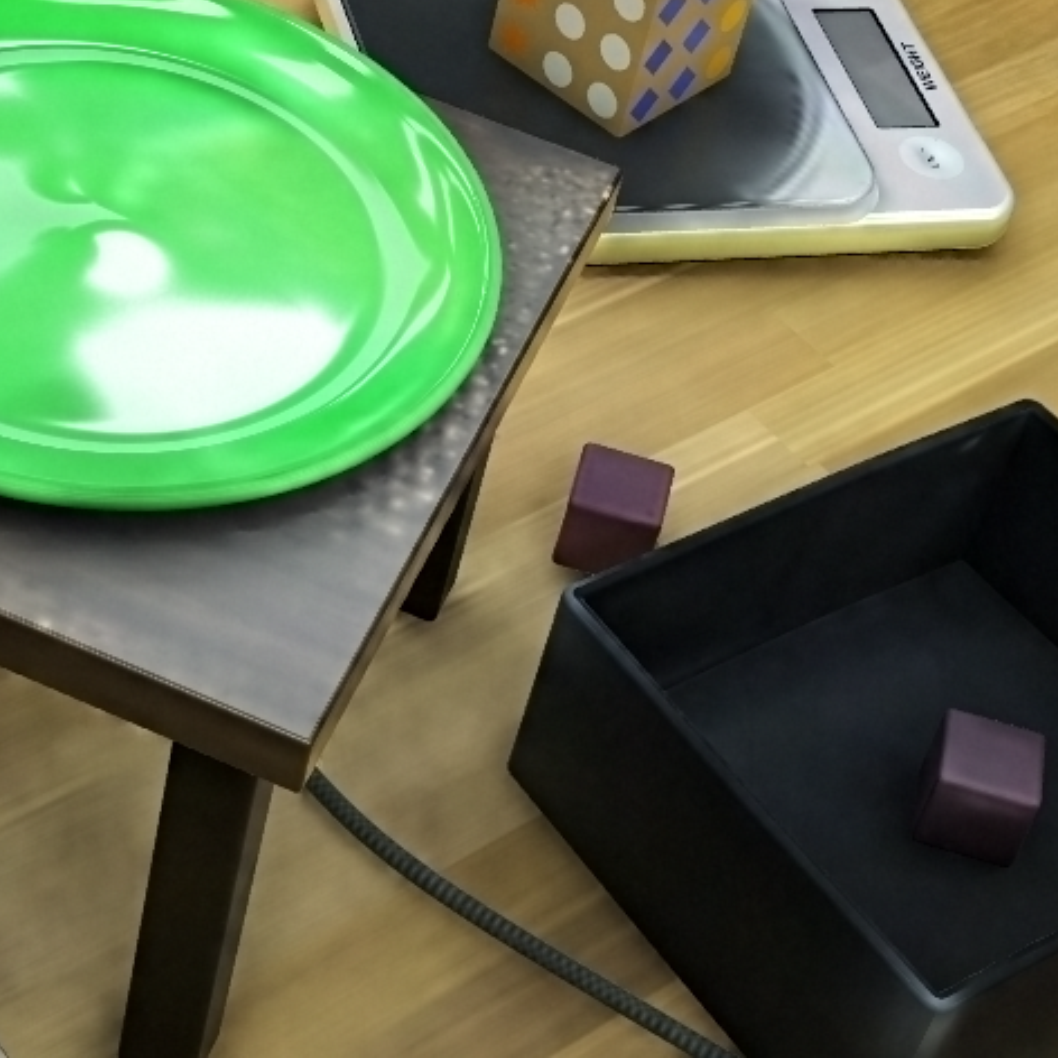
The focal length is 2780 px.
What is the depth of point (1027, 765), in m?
0.69
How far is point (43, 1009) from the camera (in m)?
0.64
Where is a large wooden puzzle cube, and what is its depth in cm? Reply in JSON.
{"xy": [561, 5], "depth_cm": 84.8}
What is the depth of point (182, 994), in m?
0.60
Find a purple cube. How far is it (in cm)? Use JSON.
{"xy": [590, 541], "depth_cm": 74.9}
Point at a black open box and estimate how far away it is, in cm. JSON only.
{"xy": [700, 785], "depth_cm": 63.1}
